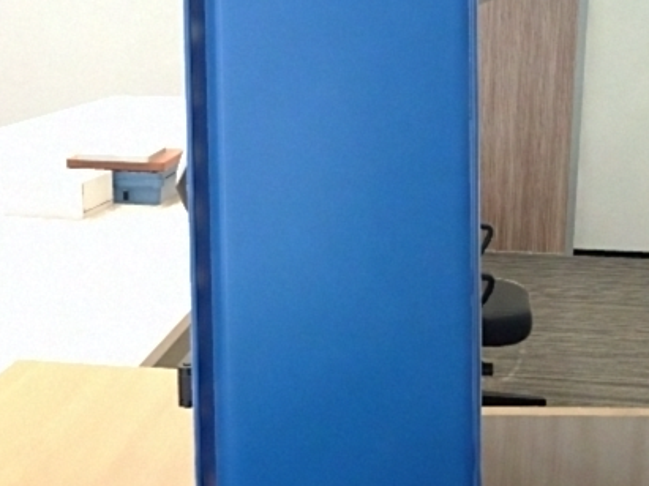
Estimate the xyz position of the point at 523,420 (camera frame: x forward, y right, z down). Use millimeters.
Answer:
(976, 192, 171)

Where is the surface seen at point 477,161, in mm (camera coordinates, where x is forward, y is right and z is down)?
(125, 19, -10)

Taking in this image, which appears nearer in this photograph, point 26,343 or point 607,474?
point 607,474

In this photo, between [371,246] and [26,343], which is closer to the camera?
[371,246]

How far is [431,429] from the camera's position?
13.0 centimetres

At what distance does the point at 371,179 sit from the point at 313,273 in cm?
1.4

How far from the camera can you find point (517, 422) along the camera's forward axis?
38.42 inches

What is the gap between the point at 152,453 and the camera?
83.9 cm

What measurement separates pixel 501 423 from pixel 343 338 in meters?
0.88

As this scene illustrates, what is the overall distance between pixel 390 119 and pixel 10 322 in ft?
5.21

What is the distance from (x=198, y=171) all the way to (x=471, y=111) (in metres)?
0.04

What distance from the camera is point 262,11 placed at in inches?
4.82

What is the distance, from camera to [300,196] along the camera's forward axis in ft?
0.41

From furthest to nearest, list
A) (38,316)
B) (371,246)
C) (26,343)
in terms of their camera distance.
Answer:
1. (38,316)
2. (26,343)
3. (371,246)

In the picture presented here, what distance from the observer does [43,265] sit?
195.3cm

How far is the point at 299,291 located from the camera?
0.13 meters

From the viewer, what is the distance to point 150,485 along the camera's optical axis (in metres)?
0.79

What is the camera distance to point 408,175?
0.12 metres

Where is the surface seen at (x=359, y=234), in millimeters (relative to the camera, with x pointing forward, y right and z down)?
(126, 4, -1)

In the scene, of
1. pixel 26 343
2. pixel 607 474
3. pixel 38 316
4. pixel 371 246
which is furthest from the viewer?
pixel 38 316

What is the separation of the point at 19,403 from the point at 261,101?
877 millimetres

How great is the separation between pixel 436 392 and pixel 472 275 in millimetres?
16
